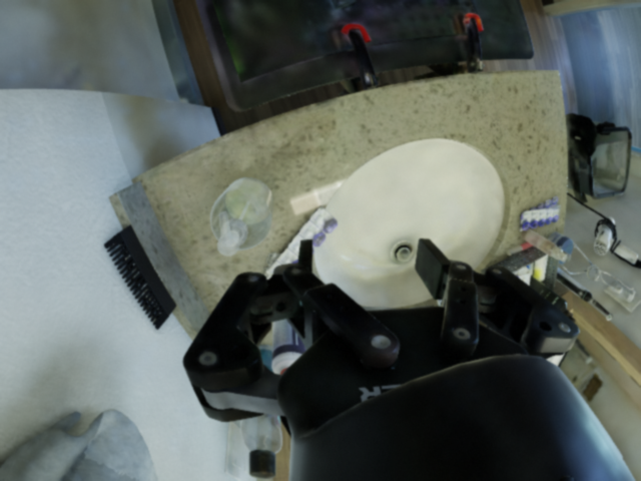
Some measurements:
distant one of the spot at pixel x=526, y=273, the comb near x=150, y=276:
spot at pixel x=526, y=273
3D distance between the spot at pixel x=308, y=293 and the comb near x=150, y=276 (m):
0.358
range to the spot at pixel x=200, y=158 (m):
0.388
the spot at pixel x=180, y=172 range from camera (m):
0.392
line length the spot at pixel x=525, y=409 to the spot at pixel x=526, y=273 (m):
0.709
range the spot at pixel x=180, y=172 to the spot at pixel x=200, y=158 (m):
0.041
